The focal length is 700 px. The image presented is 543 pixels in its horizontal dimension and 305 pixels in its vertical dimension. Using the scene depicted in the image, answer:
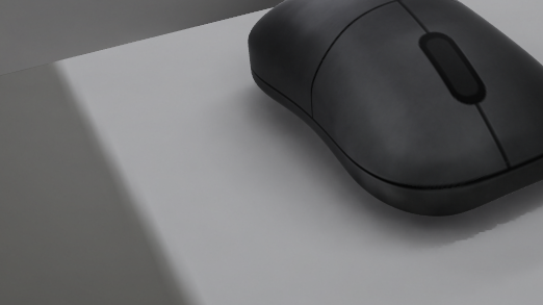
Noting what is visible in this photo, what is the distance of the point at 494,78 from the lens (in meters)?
0.17

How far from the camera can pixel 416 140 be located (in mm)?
159

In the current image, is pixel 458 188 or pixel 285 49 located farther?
pixel 285 49

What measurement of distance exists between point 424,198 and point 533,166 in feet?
0.09

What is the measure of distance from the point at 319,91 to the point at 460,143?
0.04 metres

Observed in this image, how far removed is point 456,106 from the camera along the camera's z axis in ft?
0.53

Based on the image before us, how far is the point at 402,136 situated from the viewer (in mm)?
160

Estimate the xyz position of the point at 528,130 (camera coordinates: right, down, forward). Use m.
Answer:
(0.059, -0.005, 0.163)

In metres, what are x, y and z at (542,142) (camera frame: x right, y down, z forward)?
(0.062, -0.002, 0.163)

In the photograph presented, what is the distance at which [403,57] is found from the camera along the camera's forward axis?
169 millimetres

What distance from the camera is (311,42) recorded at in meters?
0.18

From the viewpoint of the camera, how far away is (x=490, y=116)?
16.2cm

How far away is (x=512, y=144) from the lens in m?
0.16

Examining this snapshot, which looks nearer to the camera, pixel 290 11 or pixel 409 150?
pixel 409 150

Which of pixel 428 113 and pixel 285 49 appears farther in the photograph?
pixel 285 49

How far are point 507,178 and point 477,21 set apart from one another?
45 mm

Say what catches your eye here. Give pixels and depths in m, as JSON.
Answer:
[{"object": "computer mouse", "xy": [438, 66], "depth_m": 0.167}]
